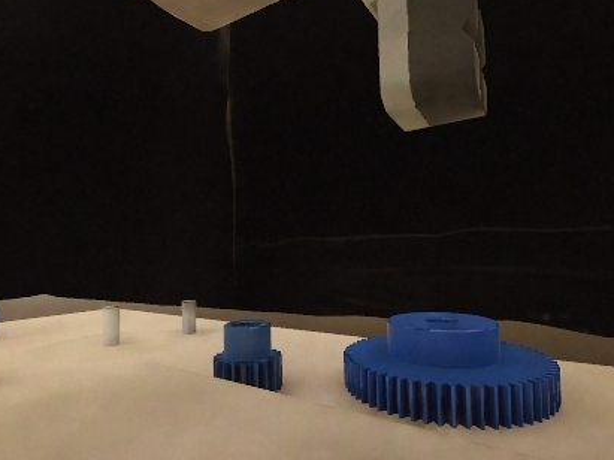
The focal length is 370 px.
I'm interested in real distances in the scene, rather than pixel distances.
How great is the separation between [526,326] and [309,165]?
0.573 meters

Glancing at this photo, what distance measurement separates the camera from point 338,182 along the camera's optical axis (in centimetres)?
71.9

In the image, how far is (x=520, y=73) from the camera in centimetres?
65.5

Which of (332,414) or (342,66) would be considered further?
(342,66)

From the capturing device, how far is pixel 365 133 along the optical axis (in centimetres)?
71.9

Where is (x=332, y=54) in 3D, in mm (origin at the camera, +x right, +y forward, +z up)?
(48, 744, 341)

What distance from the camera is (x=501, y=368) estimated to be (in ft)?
0.335

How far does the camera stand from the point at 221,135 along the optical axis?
79.9 cm

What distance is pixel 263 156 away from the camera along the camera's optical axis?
0.773 m

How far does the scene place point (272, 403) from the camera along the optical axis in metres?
0.071

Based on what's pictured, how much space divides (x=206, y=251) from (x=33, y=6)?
60.4cm

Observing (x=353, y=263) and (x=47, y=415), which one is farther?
(x=353, y=263)

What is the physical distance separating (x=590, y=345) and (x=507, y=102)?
0.591 metres

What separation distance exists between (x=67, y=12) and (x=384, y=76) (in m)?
0.992

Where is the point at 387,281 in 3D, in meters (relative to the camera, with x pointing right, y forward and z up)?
(0.143, 0.665, -0.093)

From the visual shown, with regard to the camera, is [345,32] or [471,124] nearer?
[471,124]

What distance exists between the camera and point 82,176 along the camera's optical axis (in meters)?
0.753
